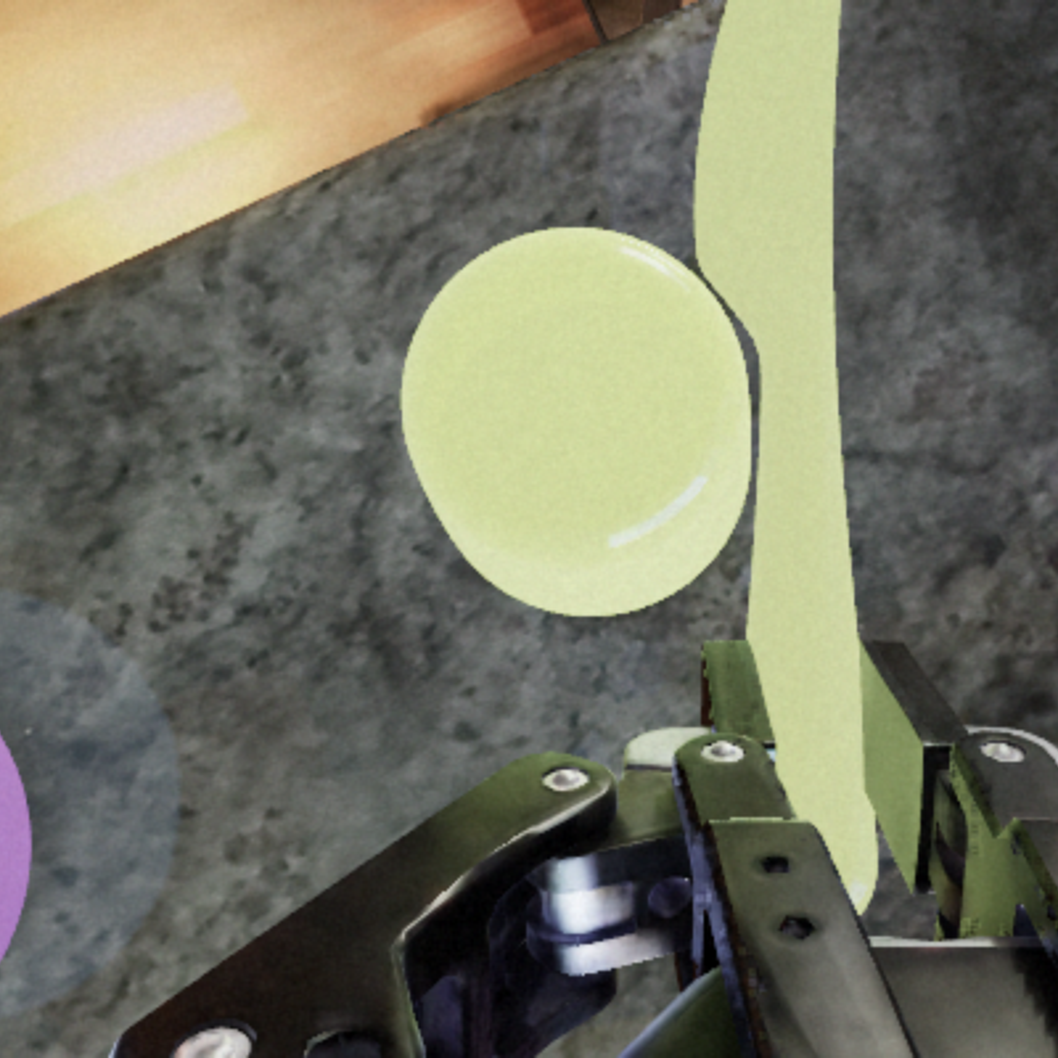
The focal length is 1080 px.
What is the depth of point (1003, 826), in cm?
10.8
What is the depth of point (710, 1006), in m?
0.087
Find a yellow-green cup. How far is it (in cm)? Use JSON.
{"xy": [517, 427], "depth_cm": 17.1}
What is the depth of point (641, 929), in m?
0.120
